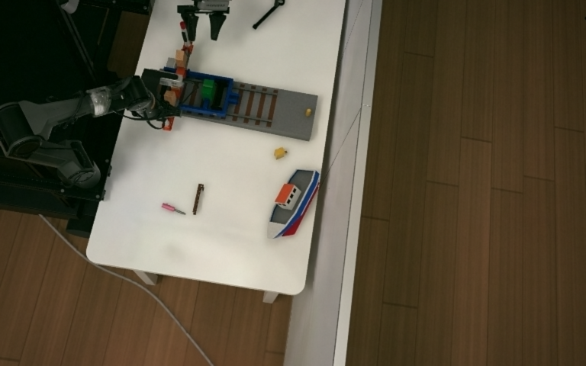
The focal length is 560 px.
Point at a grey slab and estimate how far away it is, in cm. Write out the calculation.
Location: (272, 101)
Endpoints: (245, 128), (254, 84)
Span in the image = √((254 − 245)² + (128 − 84)²) = 45 px
Actual span ≈ 13.9 cm
Depth = focal length × actual span ÷ span in the image = 560 × 13.9 ÷ 45 = 173.0 cm
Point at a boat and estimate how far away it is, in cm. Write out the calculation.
Location: (299, 188)
Endpoints: (274, 238), (309, 169)
Span in the image = √((309 − 274)² + (238 − 169)²) = 77 px
Actual span ≈ 22.6 cm
Depth = focal length × actual span ÷ span in the image = 560 × 22.6 ÷ 77 = 164.4 cm
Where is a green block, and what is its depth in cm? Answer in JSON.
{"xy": [209, 92], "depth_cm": 160.0}
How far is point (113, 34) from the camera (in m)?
1.742
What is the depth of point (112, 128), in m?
2.216
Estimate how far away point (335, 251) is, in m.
1.292
